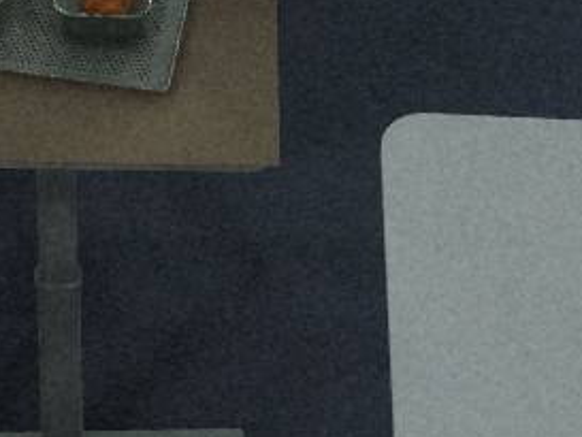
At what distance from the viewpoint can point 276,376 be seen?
16.856 feet

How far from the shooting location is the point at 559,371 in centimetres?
405.3

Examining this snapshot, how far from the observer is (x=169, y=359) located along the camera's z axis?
515.0 centimetres

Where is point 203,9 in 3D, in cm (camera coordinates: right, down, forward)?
(-11.4, -27.3, 440.9)

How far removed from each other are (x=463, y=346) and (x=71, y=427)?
102.0cm

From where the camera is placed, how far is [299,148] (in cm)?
542.5

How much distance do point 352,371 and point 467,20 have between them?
0.760 metres

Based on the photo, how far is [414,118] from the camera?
4.298 metres

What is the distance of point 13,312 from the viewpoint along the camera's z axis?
5.195m

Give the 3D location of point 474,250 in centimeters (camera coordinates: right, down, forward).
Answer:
(22.7, 4.0, 416.6)

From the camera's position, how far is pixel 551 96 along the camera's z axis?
5516mm

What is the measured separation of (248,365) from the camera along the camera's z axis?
514.8 cm

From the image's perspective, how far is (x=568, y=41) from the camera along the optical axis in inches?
220.26

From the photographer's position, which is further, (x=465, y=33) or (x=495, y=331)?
(x=465, y=33)

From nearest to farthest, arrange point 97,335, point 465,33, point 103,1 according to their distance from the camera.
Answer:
point 103,1
point 97,335
point 465,33

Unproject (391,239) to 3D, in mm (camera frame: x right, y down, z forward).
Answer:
(124, 26, 4171)

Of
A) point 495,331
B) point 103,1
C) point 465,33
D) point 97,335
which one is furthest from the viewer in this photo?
point 465,33

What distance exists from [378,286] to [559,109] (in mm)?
482

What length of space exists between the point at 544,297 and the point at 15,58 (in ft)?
2.496

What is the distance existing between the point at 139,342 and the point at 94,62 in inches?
35.93

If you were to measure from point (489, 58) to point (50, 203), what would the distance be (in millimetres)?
1244

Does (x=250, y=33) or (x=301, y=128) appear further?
(x=301, y=128)

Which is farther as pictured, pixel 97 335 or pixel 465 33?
pixel 465 33
